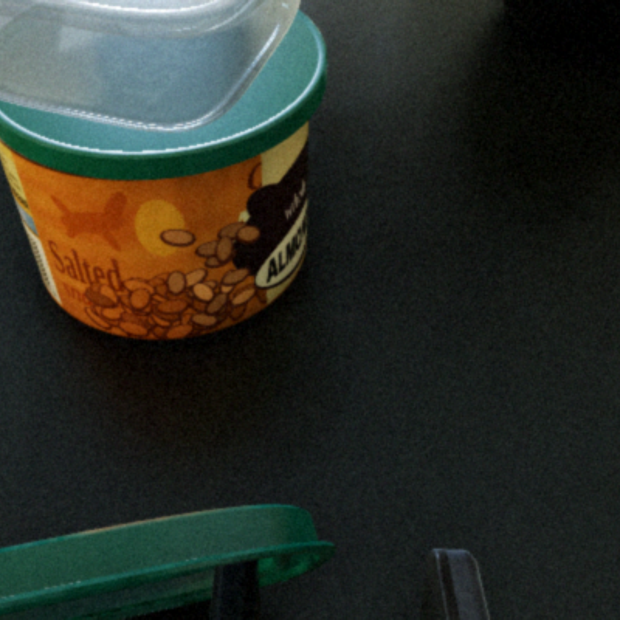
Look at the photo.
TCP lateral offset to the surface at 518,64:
8.6cm right
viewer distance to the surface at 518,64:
31.7cm
